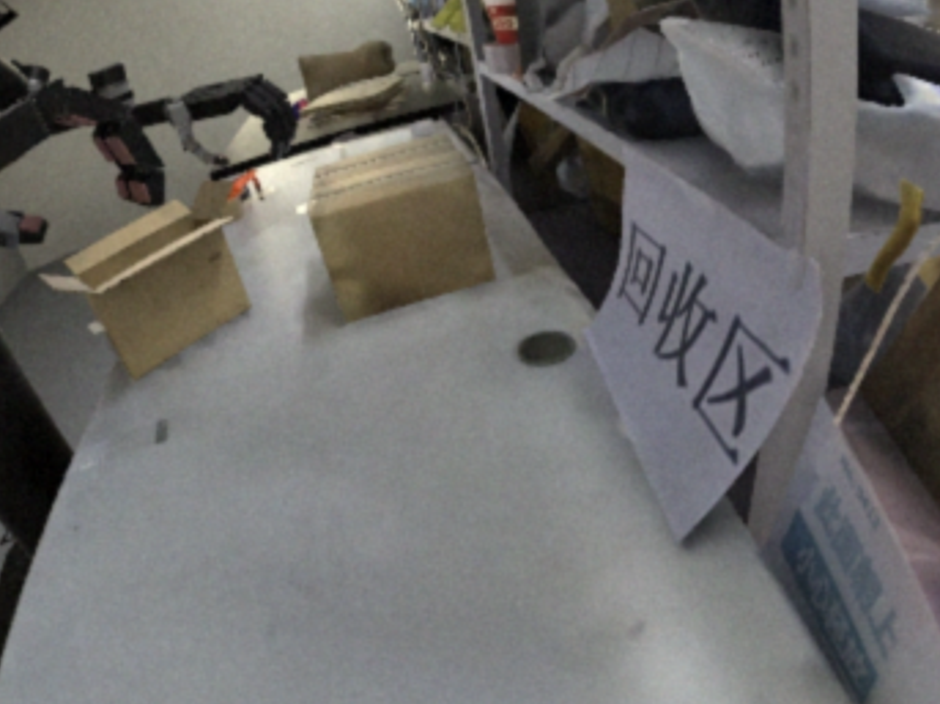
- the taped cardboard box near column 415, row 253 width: 186 mm
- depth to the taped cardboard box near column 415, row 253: 729 mm
